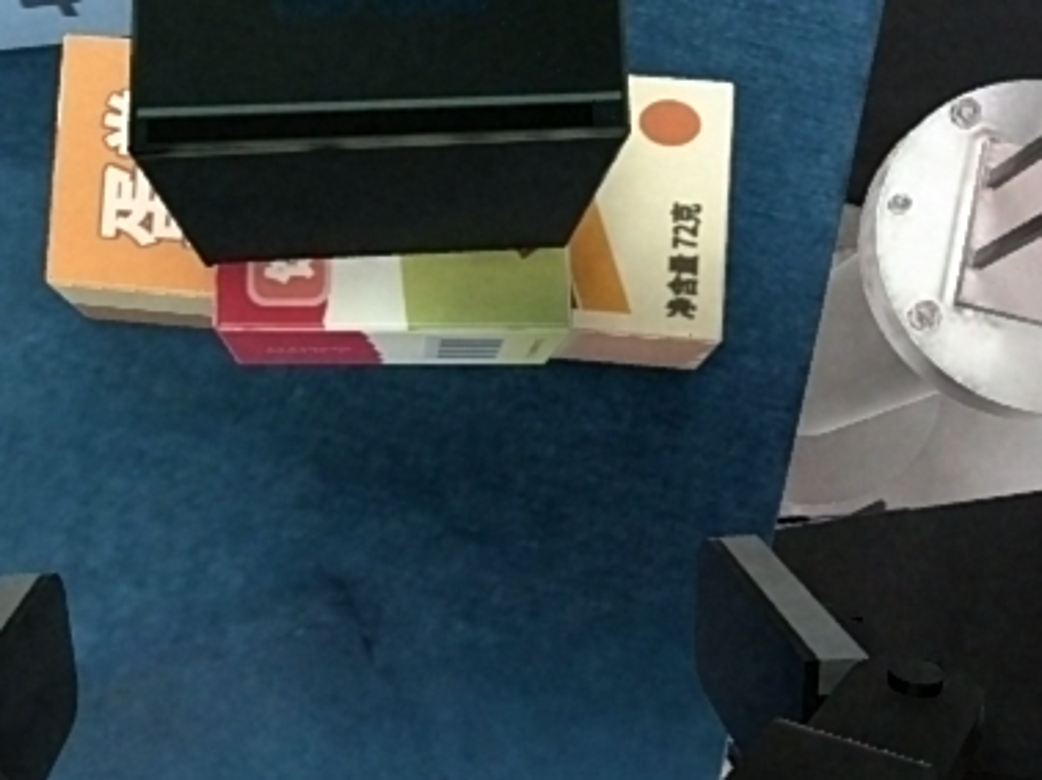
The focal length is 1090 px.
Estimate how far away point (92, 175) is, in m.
0.36
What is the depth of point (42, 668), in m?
0.14
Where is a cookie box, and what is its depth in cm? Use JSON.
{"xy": [403, 301], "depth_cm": 30.5}
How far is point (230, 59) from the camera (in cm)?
22.4
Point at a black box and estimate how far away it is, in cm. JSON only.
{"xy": [442, 73], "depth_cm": 22.6}
